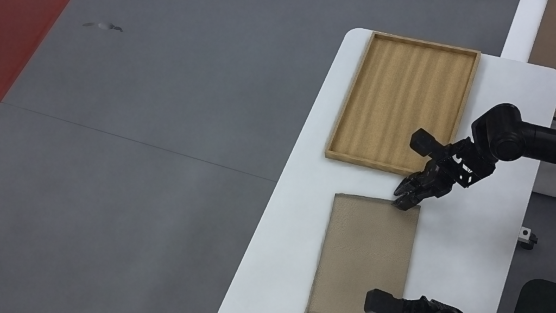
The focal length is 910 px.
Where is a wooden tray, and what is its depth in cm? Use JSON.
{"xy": [399, 40], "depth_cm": 248.9}
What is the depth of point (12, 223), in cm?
331.2
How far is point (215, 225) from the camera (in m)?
3.186
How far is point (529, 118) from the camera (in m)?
2.310
